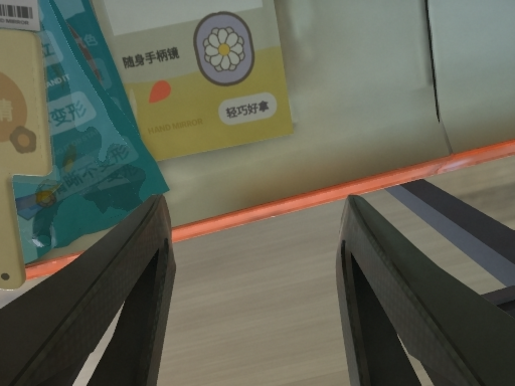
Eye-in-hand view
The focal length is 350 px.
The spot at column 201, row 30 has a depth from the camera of 0.24 m.
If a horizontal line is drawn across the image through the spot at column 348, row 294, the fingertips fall above it.
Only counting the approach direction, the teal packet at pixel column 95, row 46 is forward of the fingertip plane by 0.17 m.
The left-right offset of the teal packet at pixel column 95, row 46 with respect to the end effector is 0.11 m left.
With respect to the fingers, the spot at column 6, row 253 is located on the left.
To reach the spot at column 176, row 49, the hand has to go left.
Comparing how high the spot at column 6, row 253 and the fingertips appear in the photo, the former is lower.
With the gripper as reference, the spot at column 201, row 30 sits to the left.
